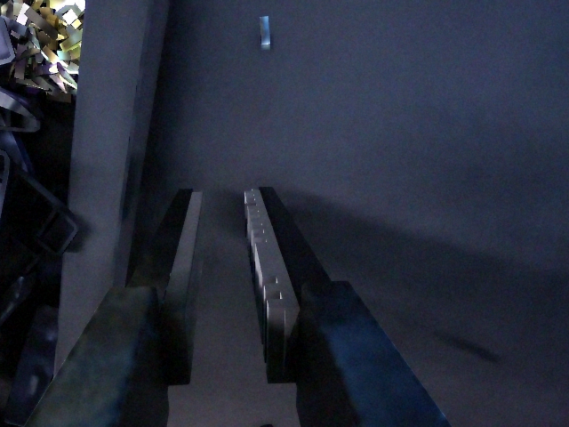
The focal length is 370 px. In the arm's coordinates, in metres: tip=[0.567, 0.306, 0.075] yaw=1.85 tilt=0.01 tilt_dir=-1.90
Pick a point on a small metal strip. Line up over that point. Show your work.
Small metal strip: at (266, 46)
Where the gripper would land: (226, 191)
Error right in the image ≈ 0.012 m
Error up in the image ≈ 0.041 m
Image right, in the arm's axes = (cos(yaw), sin(yaw)) = (cos(1.85), sin(1.85)) = (-0.276, 0.961)
Image up, in the arm's axes = (-sin(yaw), cos(yaw)) = (-0.961, -0.276)
Move = error right * image right + error up * image up = 0.012 * (-0.276, 0.961) + 0.041 * (-0.961, -0.276) = (-0.043, 0.000) m
Target = tip + move = (0.567, 0.306) + (-0.043, 0.000) = (0.524, 0.306) m
Length of the move = sqrt((-0.043)^2 + 0.000^2) = 0.043 m
Lined up before moving (within 0.02 m)? 0.043 >= 0.02, so no
